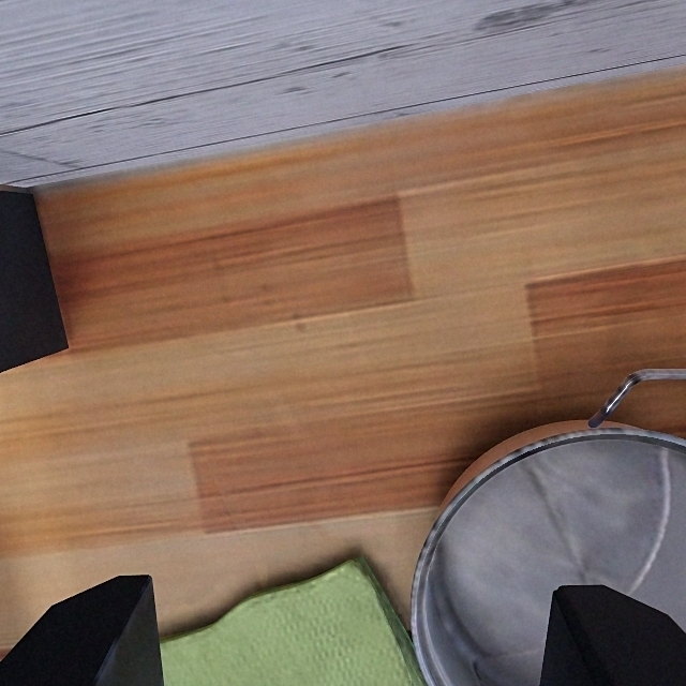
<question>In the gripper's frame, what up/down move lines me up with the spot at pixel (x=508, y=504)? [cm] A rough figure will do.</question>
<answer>down by 4 cm</answer>
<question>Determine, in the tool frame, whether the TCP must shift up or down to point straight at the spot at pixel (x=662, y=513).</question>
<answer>down</answer>
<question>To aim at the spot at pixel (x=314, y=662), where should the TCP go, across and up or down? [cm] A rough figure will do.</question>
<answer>left by 1 cm / down by 9 cm</answer>
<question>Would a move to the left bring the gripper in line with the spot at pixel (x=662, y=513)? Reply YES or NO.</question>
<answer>NO</answer>
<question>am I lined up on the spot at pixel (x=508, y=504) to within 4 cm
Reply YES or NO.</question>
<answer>NO</answer>
